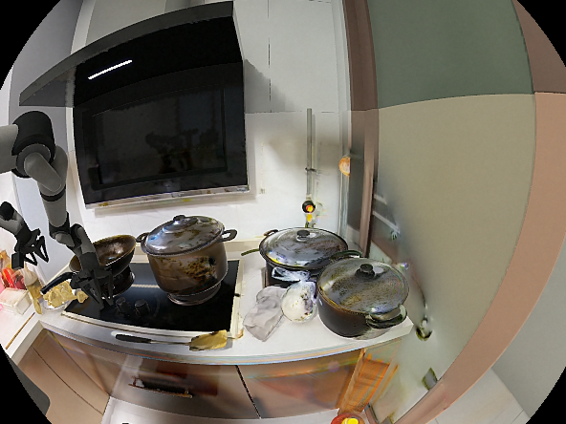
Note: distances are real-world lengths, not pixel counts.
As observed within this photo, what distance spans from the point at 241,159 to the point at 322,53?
0.604m

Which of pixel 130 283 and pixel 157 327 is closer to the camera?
pixel 157 327

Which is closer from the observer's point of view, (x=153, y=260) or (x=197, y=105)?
(x=153, y=260)

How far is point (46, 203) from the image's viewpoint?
0.242 meters

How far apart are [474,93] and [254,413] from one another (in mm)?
1349

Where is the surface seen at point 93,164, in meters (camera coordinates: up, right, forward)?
(0.241, -0.948, 0.776)

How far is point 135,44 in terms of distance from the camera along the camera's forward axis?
1.224ft

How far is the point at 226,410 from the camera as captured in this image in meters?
0.656

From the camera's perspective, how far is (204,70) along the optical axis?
692mm

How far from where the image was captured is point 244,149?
2.688 ft

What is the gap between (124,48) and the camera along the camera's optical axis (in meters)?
0.369

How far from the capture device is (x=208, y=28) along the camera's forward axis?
403 millimetres

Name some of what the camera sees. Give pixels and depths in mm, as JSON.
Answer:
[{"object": "dark lidded pot", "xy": [332, 316], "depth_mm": 499}, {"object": "black range hood", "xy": [141, 113], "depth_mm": 758}, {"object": "plastic bag", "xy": [306, 294], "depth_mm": 593}, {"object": "gas fixture", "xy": [310, 208], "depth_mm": 918}]

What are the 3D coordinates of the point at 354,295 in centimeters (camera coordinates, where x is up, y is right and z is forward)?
(-20.5, 17.4, 48.5)

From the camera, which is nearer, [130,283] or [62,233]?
[62,233]

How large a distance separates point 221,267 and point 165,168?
0.527 metres

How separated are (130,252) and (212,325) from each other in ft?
1.408

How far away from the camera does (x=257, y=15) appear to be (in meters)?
0.687
